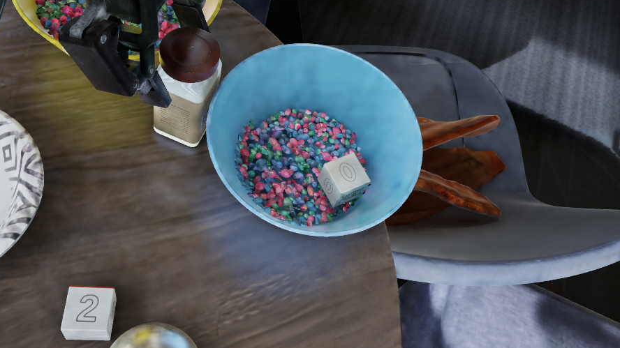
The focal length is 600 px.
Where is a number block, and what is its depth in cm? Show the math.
Pixel: (88, 310)
Edge pixels: (87, 340), (89, 285)
Apparent size = √((89 - 87)² + (340 - 285)²) = 55 px
True size ≈ 3.9 cm
Depth = focal length × true size / apparent size = 600 × 3.9 / 55 = 42.5 cm
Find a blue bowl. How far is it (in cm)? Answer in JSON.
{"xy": [336, 73], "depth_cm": 54.2}
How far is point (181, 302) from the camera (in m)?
0.453
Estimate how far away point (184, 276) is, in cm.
46.3
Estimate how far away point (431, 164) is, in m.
1.378
